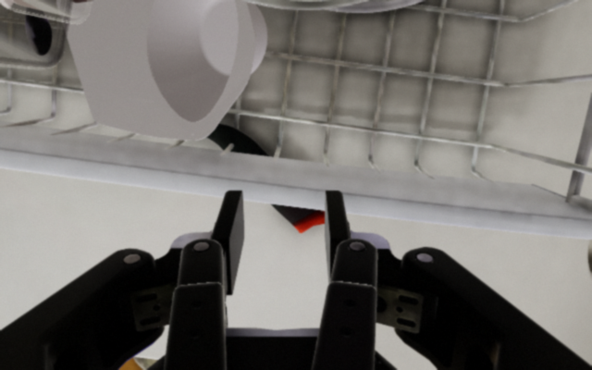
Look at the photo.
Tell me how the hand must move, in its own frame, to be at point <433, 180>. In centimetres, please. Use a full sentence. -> In the end effector's own frame, reaching point <433, 180> takes a move of 9.2 centimetres to the right, 3.3 centimetres down and 10.5 centimetres forward.
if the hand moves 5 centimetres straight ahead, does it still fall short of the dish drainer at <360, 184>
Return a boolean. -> true
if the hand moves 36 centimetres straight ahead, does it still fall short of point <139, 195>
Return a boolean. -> false
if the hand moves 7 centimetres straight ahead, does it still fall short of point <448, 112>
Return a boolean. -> true
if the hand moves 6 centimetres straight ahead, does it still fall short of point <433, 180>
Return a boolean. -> true
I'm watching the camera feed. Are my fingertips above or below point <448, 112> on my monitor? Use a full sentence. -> In the picture, the fingertips are below point <448, 112>.
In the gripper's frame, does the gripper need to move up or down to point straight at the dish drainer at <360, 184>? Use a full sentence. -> To aim directly at the dish drainer at <360, 184>, the end effector must shift, in its own frame, down.
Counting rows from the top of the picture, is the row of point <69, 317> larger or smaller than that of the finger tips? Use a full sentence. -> The row number is larger for point <69, 317>.
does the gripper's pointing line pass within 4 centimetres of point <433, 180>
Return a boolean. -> false
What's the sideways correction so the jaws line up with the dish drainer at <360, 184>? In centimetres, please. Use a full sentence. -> The left/right displacement of the dish drainer at <360, 184> relative to the tool tip is 4.0 centimetres to the right.
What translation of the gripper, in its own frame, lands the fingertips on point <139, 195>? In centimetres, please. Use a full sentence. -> The TCP reaches point <139, 195> after a tool-frame translation of 12.0 centimetres to the left, 7.4 centimetres down and 16.6 centimetres forward.
